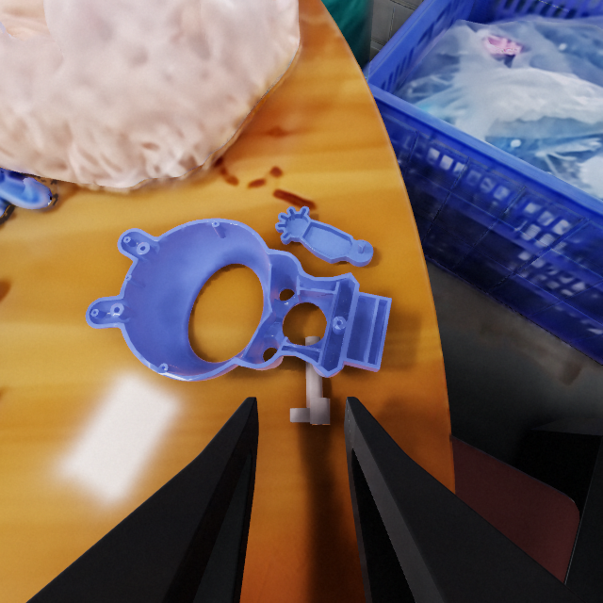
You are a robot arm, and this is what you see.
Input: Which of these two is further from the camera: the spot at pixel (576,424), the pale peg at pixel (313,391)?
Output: the spot at pixel (576,424)
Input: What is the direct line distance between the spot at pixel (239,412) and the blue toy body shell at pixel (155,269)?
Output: ~7.5 cm
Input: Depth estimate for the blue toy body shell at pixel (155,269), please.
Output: ~13.5 cm
